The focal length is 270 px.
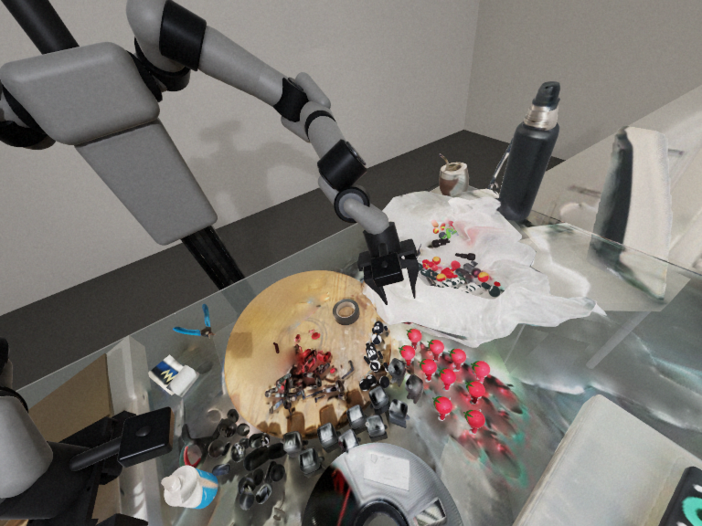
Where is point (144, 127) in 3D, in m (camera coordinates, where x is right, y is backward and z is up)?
(-0.443, -0.584, 0.291)

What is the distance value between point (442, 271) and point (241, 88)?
0.599 meters

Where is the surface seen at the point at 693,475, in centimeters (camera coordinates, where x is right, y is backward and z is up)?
(40.5, -32.2, -25.2)

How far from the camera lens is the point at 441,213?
85.4cm

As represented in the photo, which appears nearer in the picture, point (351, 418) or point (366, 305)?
point (351, 418)

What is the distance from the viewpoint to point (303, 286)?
2.322ft

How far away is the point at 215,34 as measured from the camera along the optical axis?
0.501 meters

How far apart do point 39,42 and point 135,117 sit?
0.156 metres

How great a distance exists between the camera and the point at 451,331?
551 mm

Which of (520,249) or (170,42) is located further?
(520,249)

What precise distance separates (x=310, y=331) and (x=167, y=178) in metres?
0.501

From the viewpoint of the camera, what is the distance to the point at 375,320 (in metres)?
0.599

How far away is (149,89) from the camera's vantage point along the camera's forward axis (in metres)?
0.550

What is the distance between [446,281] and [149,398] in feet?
2.239

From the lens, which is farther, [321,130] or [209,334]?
[209,334]

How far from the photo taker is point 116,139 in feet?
1.867

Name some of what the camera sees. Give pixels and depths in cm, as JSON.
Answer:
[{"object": "white glue bottle", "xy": [198, 494], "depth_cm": 39.9}, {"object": "black thermos", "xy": [517, 200], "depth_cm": 73.3}, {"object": "round wooden board", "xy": [281, 306], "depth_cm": 67.1}]

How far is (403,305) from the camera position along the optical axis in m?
0.596
